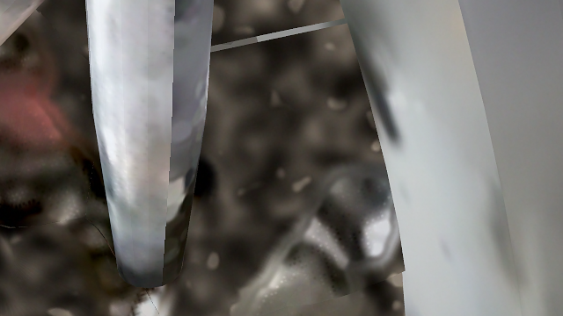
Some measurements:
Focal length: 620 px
How far is point x=36, y=192 from the long silver rod at x=141, y=114? 1.5 inches
I'd like the distance from the camera to point x=449, y=220. 3.9 inches
Estimate depth: point x=92, y=13. 3.4 inches
Which of the two, point x=539, y=270 or point x=36, y=192, is further from the camera? point x=36, y=192
How far from the camera would you say point x=237, y=92 is? 4.6 inches
What's the depth of the long silver rod at x=141, y=114 in this frame? 3.6 inches
Point x=511, y=27 is how far from the camera? 3.0 inches
